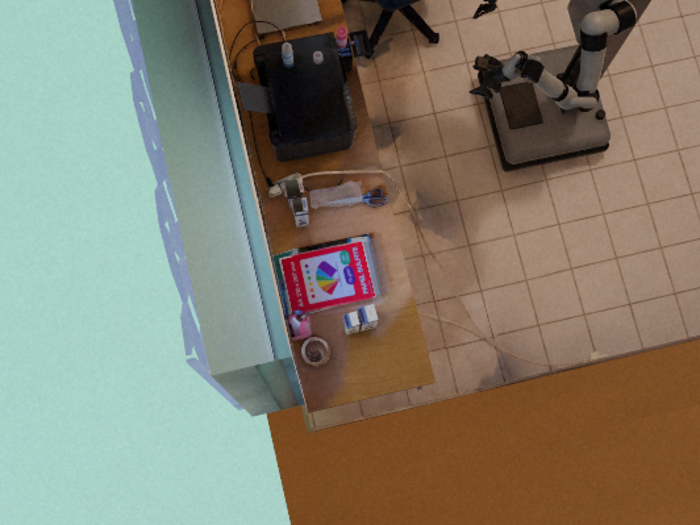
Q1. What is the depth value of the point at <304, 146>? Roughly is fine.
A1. 3.5 m

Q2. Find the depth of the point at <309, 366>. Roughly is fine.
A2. 3.5 m

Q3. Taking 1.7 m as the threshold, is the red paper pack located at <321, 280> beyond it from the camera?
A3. Yes

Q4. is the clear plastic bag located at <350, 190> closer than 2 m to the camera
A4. No

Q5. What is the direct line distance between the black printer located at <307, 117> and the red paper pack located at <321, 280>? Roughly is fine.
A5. 0.6 m

